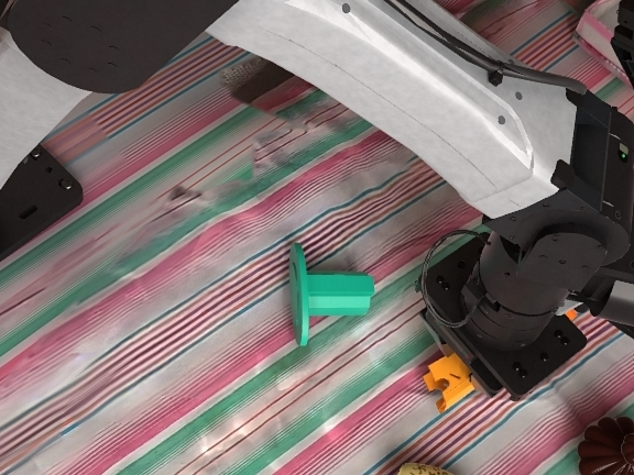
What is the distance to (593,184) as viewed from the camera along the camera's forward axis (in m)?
0.48

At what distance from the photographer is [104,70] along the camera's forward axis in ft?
1.45

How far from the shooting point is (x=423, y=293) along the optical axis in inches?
23.75

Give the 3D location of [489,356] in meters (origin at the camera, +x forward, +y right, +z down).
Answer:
(0.633, 0.109, 0.076)

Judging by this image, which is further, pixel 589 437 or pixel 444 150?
pixel 589 437

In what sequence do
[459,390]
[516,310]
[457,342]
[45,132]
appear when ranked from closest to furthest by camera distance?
[45,132]
[516,310]
[457,342]
[459,390]

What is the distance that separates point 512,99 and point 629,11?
22.5cm

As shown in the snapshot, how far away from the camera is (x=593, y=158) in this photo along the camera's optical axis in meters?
0.49

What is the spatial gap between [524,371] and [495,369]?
0.059ft

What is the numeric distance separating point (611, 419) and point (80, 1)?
0.49 metres

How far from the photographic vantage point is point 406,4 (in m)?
0.42

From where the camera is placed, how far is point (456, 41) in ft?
1.42

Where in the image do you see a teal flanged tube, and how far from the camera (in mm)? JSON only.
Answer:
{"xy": [317, 286], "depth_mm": 736}

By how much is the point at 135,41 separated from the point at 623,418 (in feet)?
1.55

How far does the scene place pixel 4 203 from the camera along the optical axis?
0.77 m

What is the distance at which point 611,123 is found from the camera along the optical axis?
50.1 centimetres

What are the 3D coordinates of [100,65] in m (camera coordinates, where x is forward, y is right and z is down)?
(0.440, -0.095, -0.075)

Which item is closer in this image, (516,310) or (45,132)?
(45,132)
